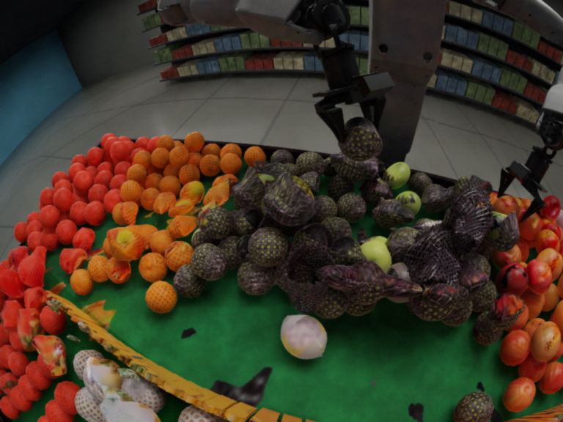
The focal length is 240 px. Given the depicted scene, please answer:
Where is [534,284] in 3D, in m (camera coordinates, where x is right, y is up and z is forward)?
(0.513, -0.150, 0.282)

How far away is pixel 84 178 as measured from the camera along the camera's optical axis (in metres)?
0.650

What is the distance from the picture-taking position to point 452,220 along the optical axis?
333 mm

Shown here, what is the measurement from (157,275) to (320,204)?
0.401 meters

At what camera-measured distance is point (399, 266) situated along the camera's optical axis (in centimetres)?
37.8

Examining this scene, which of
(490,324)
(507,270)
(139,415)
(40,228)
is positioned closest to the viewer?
(139,415)

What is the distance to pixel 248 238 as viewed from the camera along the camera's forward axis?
46.6 cm

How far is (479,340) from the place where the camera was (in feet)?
1.023

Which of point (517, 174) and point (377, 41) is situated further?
point (377, 41)

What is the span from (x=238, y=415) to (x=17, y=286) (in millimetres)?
755

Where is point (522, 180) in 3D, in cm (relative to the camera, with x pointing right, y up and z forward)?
(48.2, 6.1, 31.1)

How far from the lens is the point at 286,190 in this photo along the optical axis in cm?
39.7

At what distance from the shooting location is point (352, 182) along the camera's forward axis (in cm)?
55.1

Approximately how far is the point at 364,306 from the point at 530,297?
0.414 meters

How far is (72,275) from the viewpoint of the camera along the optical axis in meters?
0.440

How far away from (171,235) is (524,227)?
0.879 metres

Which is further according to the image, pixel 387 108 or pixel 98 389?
pixel 387 108
